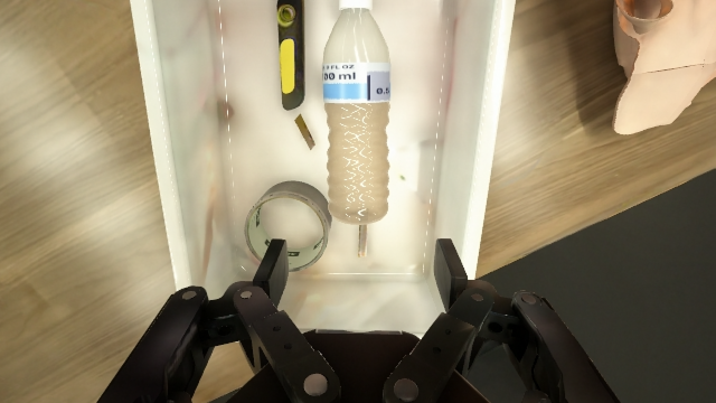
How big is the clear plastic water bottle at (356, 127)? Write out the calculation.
Real size: about 18.5 cm
Edges: (356, 8), (356, 225)
Size in pixels = 225 - 8 = 217 px
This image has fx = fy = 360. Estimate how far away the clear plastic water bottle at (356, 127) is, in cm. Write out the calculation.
Depth = focal length * real size / size in pixels = 360 * 18.5 / 217 = 30.7 cm
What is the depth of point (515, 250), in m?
0.414
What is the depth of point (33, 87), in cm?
36.3
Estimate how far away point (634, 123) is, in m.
0.330
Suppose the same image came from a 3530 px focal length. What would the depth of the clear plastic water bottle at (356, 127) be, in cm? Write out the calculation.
Depth = focal length * real size / size in pixels = 3530 * 18.5 / 217 = 300.9 cm
